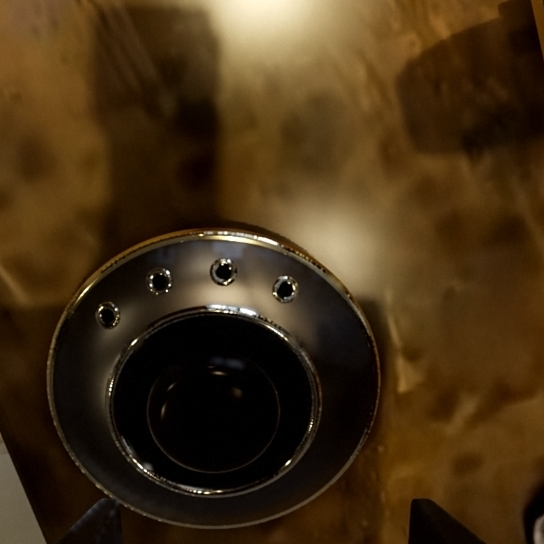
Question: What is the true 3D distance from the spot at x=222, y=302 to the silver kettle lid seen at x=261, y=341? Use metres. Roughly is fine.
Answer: 0.02 m

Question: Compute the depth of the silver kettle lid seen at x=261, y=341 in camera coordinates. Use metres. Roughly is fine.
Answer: 0.15 m

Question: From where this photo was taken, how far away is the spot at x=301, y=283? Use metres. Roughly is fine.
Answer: 0.14 m

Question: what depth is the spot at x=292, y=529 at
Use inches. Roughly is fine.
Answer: 7 in

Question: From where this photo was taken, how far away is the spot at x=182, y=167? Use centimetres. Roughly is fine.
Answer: 14 cm

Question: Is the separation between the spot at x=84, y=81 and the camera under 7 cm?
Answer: Nope

